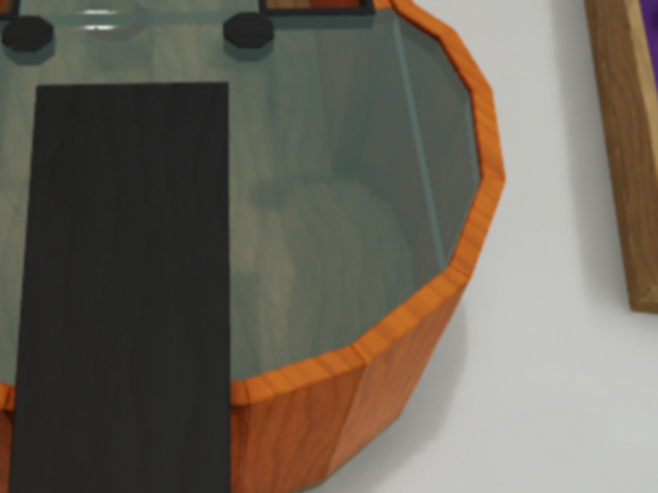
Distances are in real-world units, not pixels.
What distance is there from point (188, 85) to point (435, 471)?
0.10m

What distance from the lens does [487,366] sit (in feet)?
0.65

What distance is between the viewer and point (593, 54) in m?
0.26

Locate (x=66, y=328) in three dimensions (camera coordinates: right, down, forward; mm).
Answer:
(-38, 12, 115)

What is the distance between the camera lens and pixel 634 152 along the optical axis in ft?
0.73

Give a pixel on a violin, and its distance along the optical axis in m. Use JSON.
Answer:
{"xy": [148, 258], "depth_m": 0.123}

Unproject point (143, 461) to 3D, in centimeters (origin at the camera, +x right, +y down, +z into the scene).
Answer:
(-2.5, 2.9, 10.5)

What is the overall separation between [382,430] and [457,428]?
0.76 inches

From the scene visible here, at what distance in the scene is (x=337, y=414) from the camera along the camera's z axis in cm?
14.0

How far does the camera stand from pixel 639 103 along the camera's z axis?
224 millimetres

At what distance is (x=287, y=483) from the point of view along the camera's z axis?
16.2cm

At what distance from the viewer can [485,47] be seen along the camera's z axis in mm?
261

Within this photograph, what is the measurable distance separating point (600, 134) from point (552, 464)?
10.2cm

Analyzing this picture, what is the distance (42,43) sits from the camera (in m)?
0.16
